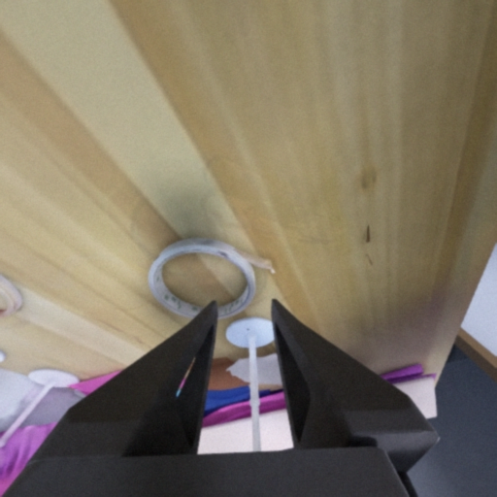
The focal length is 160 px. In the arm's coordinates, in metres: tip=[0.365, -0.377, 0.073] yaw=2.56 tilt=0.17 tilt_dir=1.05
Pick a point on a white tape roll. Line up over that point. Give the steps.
White tape roll: at (241, 263)
Where the gripper would land: (243, 269)
Gap right in the image ≈ -0.002 m
Gap up in the image ≈ 0.017 m
Image right, in the arm's axes = (cos(yaw), sin(yaw)) = (cos(2.56), sin(2.56)) = (-0.836, 0.549)
Image up, in the arm's axes = (-sin(yaw), cos(yaw)) = (-0.549, -0.836)
Move = gap right × image right + gap up × image up = -0.002 × (-0.836, 0.549) + 0.017 × (-0.549, -0.836) = (-0.008, -0.015) m
New position = tip + move = (0.365, -0.377) + (-0.008, -0.015) = (0.357, -0.392) m
Length of the move = √((-0.008)² + (-0.015)²) = 0.017 m
Lined up before the move (within 0.02 m)? 0.017 < 0.02, so yes
